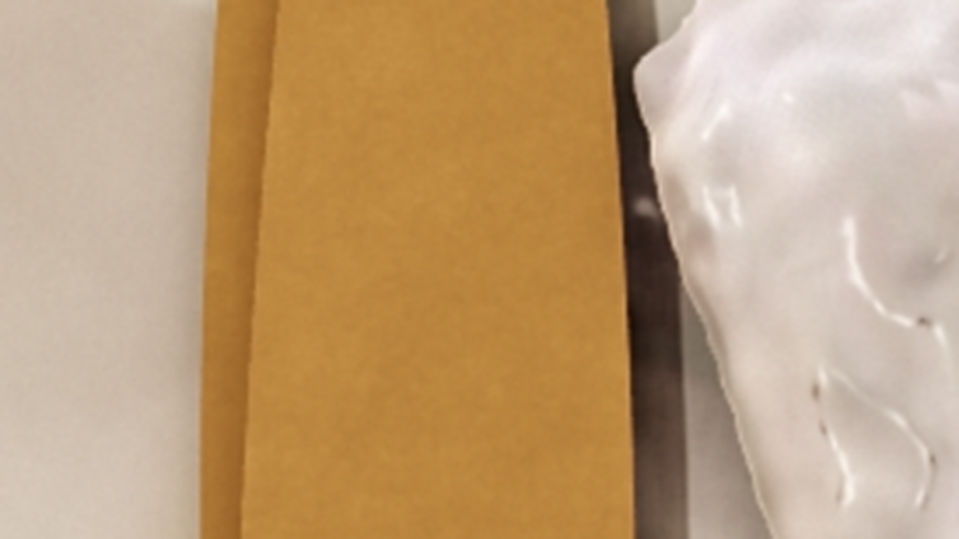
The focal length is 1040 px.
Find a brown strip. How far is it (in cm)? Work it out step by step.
Location: (365, 379)
Opposite edges: (252, 342), (629, 348)
Span in the image = sqrt((629 - 252)^2 + (348 - 342)^2) = 377 px
Physical span ≈ 6.4 cm
Distance from the camera = focal length * physical span / span in the image = 1040 * 6.4 / 377 = 17.7 cm
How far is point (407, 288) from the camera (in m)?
0.177
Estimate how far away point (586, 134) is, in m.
0.188
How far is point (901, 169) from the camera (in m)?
0.148
